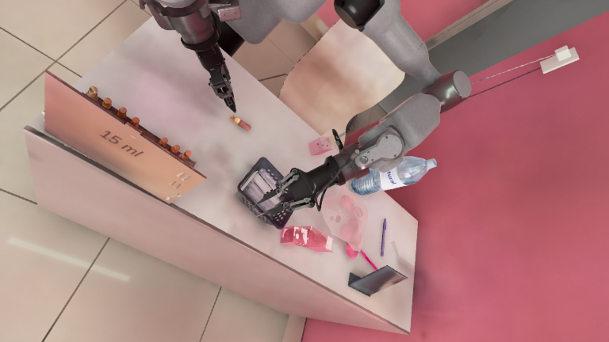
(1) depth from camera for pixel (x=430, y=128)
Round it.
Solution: 67 cm
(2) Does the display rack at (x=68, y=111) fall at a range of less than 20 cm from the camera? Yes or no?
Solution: no
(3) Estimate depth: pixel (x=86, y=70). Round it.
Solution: 126 cm
